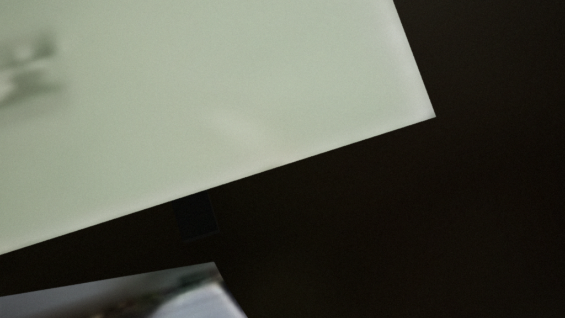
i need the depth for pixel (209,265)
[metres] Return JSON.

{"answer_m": 0.345}

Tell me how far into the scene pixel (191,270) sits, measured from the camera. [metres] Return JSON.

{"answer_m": 0.344}

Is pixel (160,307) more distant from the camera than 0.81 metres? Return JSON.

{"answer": false}

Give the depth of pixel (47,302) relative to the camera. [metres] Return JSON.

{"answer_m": 0.340}

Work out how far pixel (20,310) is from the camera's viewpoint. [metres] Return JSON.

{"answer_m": 0.340}

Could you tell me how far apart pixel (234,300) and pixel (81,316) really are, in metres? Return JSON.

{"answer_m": 0.080}

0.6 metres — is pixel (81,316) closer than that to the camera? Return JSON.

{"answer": true}

